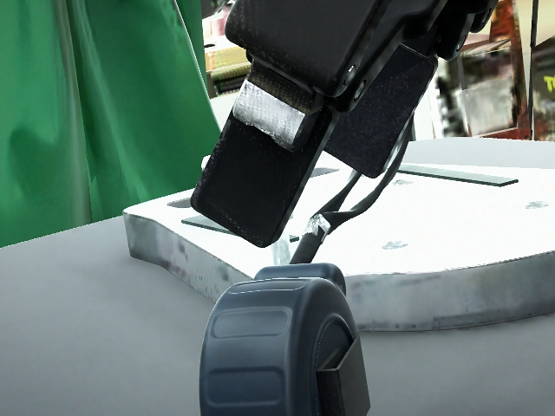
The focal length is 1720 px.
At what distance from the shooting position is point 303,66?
13.92 inches

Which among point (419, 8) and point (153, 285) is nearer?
point (419, 8)

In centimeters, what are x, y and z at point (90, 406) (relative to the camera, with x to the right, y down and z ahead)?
(-6.4, 6.8, 59.0)

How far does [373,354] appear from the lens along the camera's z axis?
23.66 inches

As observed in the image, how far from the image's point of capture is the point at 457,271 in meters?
0.612

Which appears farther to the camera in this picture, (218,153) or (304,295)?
(304,295)

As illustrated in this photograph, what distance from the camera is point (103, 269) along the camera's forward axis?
807 millimetres

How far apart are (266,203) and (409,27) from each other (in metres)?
0.051

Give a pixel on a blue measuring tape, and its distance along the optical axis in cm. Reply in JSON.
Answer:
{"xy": [272, 364], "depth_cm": 43.3}

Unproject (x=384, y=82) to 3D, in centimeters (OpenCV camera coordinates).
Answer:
(2.9, -3.4, 47.3)

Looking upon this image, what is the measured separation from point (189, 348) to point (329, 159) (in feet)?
0.832

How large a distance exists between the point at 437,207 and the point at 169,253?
0.127 meters

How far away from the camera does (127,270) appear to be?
31.40 inches

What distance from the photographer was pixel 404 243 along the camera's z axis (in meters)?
0.658

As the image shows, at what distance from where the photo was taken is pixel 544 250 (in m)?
0.618

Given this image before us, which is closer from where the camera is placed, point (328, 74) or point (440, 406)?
point (328, 74)

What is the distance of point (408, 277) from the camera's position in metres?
0.617

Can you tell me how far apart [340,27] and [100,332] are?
1.185ft
